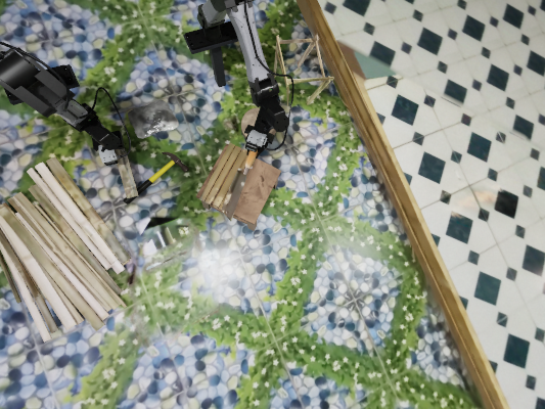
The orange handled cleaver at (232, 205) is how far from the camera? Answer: Looks like 0.946 m.
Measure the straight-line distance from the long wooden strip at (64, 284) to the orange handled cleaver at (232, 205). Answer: About 0.779 m apart.
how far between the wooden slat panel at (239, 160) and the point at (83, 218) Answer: Straight line: 0.736 m.
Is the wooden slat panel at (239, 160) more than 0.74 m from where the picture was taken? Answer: yep
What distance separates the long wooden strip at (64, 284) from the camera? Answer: Approximately 1.082 m.
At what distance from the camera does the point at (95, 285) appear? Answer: It's about 1.099 m away.
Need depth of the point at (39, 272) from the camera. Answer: 1.088 m from the camera.
